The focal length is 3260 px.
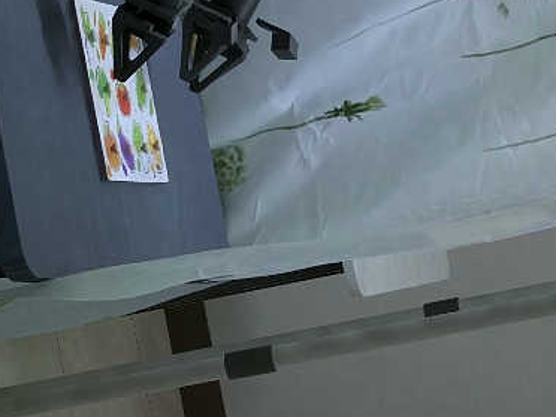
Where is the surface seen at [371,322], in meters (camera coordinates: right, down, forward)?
(0.130, 0.158, 4.546)

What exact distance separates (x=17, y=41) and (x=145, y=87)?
494mm

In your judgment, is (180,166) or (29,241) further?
(180,166)

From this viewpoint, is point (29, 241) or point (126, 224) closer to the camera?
point (29, 241)

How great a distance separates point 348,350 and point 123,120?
818 millimetres

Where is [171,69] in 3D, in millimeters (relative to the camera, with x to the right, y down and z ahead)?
(-142, -185, 4336)

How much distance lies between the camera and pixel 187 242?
13.885 feet

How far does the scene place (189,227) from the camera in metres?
4.257

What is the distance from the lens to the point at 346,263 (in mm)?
5348

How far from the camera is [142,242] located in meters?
4.001

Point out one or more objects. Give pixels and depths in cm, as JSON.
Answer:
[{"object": "white vegetable puzzle board", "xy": [120, 177], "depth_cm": 392.5}]

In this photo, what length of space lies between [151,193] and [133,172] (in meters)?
0.100

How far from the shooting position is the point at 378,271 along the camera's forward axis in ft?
18.244

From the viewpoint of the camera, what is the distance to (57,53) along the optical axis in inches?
149.02

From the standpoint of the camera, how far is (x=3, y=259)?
3.490 m

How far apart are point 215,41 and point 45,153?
260mm

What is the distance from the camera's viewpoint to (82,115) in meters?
3.841
